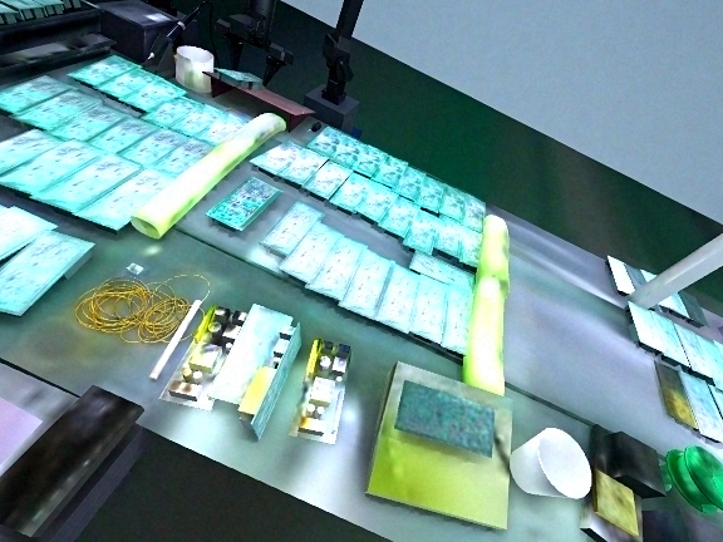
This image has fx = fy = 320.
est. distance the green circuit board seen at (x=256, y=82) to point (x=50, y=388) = 77.9 cm
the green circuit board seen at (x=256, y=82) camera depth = 85.2 cm
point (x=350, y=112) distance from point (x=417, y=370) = 90.6 cm
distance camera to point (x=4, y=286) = 42.6 cm
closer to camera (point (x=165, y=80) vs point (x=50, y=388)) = point (x=50, y=388)
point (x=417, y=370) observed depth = 46.1 cm
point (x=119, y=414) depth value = 37.8 cm
